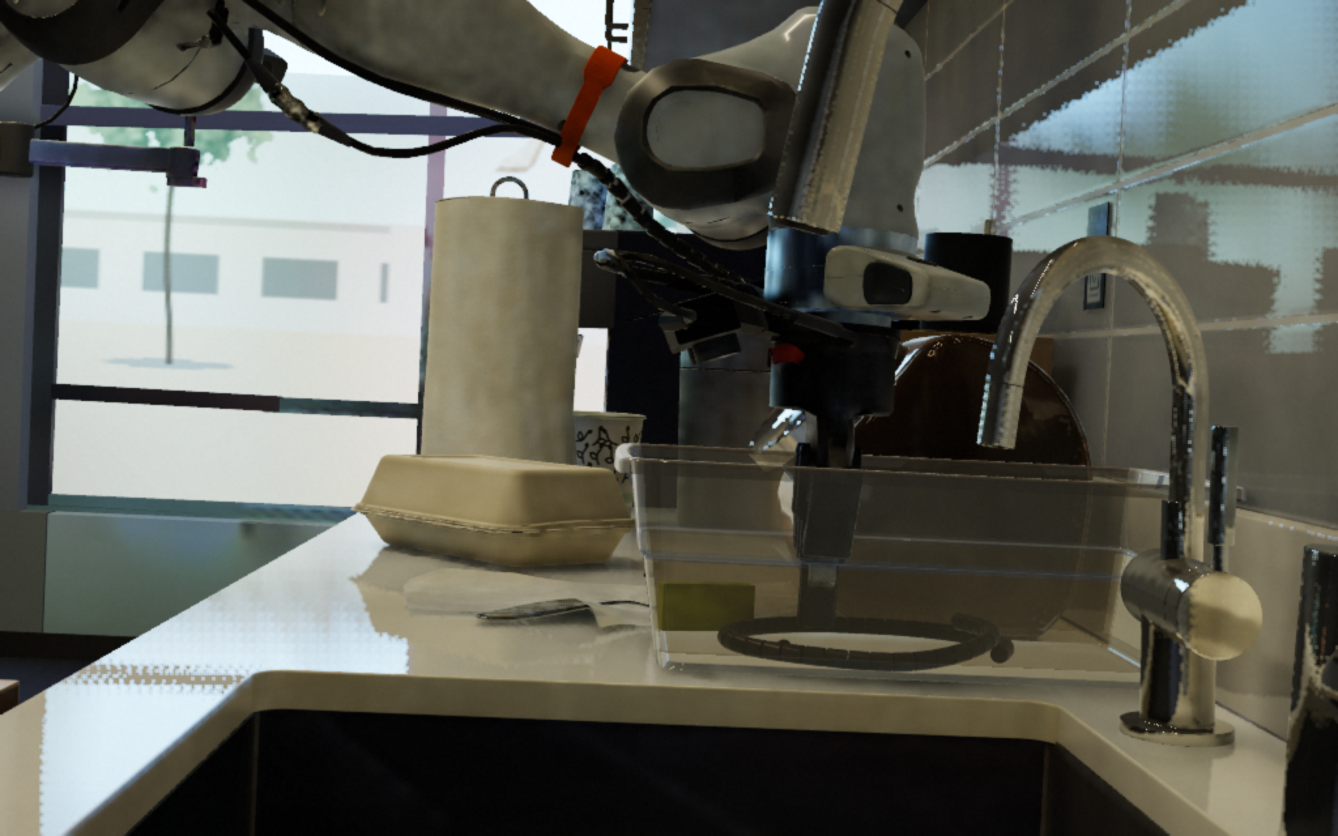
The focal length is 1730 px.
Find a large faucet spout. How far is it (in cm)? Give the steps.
Position in the image: (852, 26)
Edges: (795, 100), (867, 119)
Apparent size = sqrt((867 - 795)^2 + (119 - 100)^2) = 74 px
True size: about 2.7 cm
Distance = focal length * true size / apparent size = 1730 * 2.7 / 74 = 63.1 cm
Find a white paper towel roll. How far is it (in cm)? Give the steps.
Position in the image: (528, 365)
Edges: (428, 324), (578, 333)
Apparent size = sqrt((578 - 428)^2 + (333 - 324)^2) = 150 px
True size: about 14.9 cm
Distance = focal length * true size / apparent size = 1730 * 14.9 / 150 = 171.8 cm
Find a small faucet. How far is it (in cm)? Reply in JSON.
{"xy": [1188, 605], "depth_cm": 77.3}
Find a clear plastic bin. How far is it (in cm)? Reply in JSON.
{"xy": [715, 529], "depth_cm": 91.8}
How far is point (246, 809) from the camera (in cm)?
88.1
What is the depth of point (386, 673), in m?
0.895
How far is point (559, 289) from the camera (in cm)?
169.9
